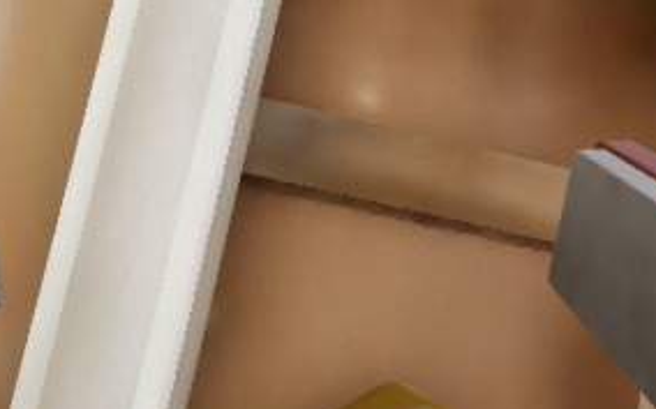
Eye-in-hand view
The small flat strip at pixel x=449, y=169 and the point at x=162, y=114 differ in depth, and the closer of them is the point at x=162, y=114.
The straight-line distance between the point at x=580, y=377 and the small flat strip at pixel x=449, y=169 is 6 centimeters.
The segment joining the point at x=343, y=35 and the point at x=412, y=368 has a length of 8 centimeters.
